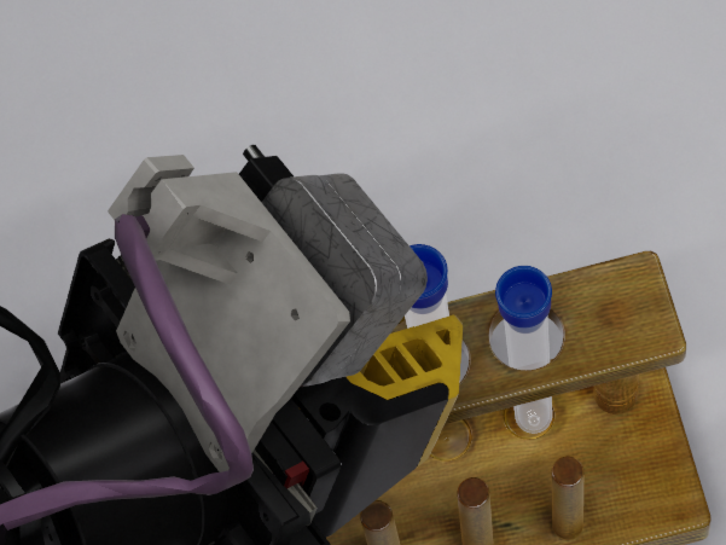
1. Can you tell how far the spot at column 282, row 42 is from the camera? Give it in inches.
39.9
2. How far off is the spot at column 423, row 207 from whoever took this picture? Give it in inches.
38.8
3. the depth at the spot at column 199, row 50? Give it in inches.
40.0
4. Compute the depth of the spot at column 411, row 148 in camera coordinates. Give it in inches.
39.2
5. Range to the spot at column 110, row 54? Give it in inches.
40.1
